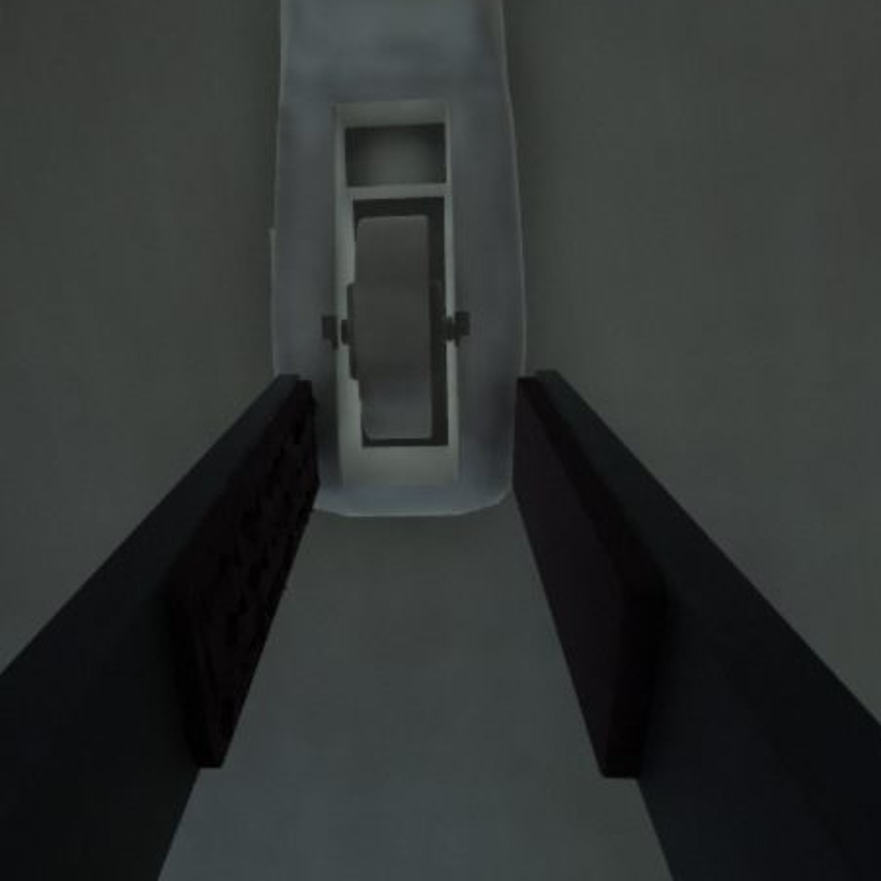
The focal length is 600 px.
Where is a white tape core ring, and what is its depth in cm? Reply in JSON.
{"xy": [400, 351], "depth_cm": 9.5}
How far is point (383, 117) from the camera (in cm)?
12.0
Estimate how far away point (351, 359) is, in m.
0.107
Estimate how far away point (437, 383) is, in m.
0.143
